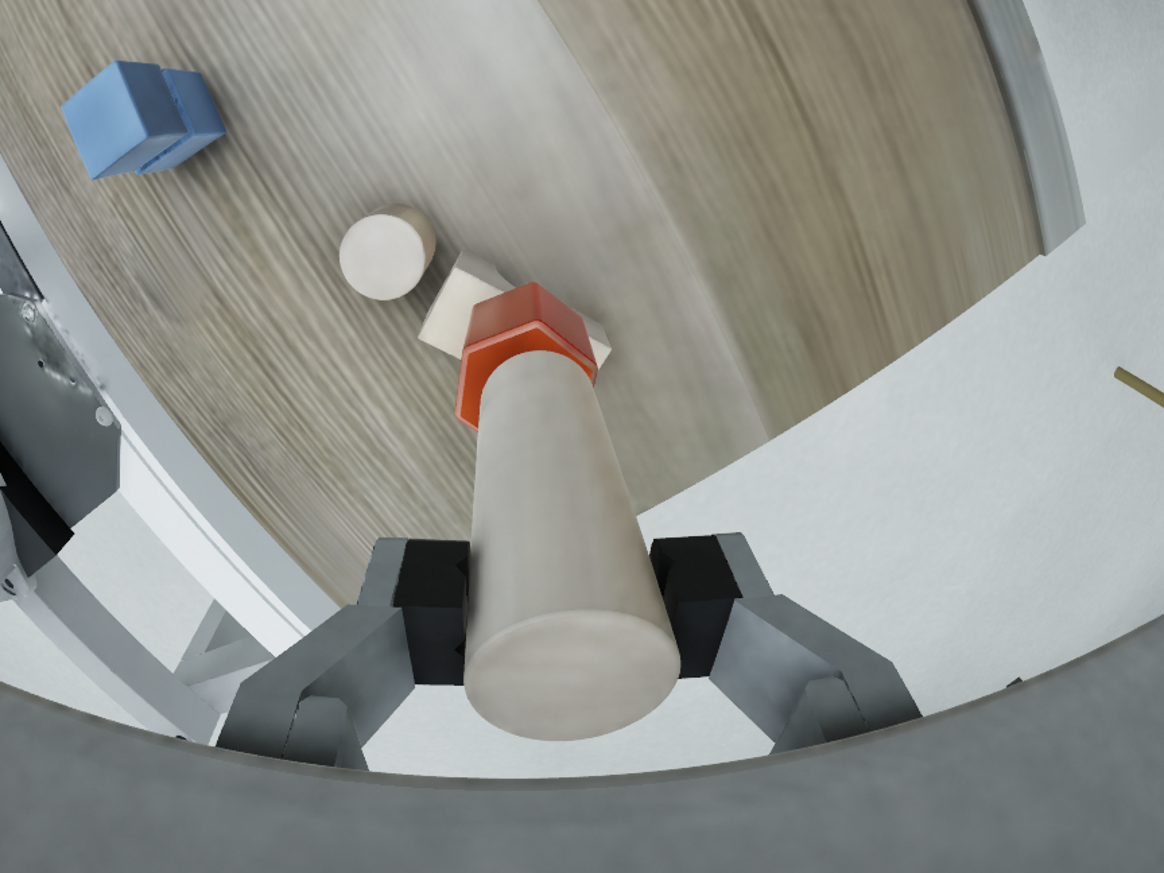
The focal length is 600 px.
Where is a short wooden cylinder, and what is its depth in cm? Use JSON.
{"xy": [408, 244], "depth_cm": 18.8}
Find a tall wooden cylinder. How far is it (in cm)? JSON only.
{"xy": [547, 495], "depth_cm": 9.0}
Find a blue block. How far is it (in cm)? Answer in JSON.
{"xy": [107, 128], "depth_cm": 14.5}
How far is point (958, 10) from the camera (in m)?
0.174
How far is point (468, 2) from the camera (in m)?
0.183
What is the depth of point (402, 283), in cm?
19.3
